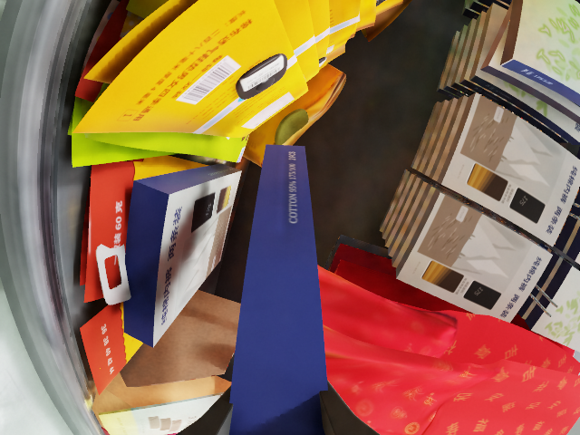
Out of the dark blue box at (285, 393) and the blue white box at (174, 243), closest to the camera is the dark blue box.
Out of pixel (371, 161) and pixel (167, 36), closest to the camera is pixel (167, 36).
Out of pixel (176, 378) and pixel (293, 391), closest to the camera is pixel (293, 391).
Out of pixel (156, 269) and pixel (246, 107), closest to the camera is pixel (156, 269).
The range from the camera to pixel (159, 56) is 4 inches.
